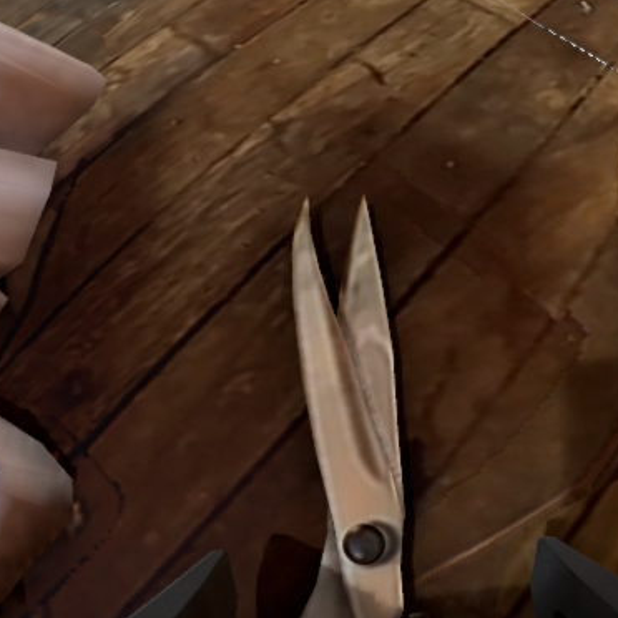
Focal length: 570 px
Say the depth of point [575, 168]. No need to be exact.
Close to 0.16 metres.
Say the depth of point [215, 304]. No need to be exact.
Close to 0.15 metres.
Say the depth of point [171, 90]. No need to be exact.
Close to 0.18 metres.
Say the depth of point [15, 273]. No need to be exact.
Close to 0.16 metres.
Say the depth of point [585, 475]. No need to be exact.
Close to 0.12 metres.
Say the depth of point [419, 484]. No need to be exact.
Close to 0.12 metres.
